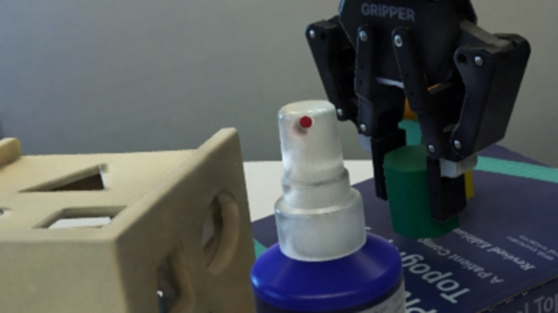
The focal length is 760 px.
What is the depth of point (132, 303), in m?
0.282
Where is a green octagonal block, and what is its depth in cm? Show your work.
Location: (419, 223)
Endpoints: (414, 144), (427, 238)
Apparent size = √((427 - 414)² + (238 - 144)²) = 95 px
Real size ≈ 5.4 cm
Distance = focal length × real size / apparent size = 760 × 5.4 / 95 = 43.2 cm
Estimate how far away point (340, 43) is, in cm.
42.9
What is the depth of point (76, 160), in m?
0.413
